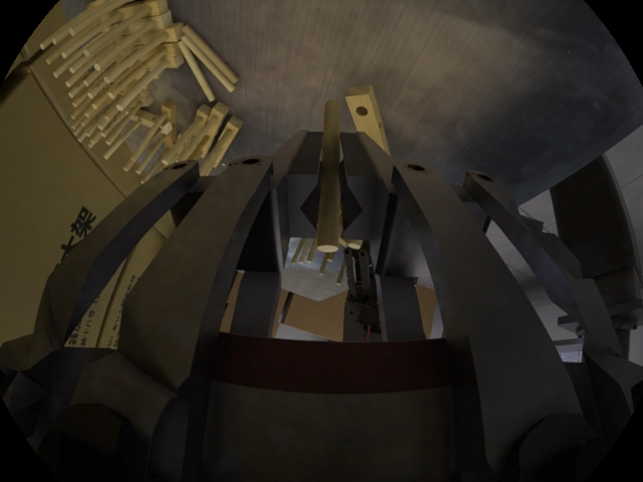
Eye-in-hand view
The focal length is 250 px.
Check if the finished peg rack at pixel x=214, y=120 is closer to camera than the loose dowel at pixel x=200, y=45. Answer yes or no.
No
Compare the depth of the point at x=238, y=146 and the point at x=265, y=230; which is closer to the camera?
The point at x=265, y=230
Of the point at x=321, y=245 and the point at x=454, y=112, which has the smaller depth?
The point at x=321, y=245
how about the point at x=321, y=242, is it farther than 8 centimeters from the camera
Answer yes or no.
Yes
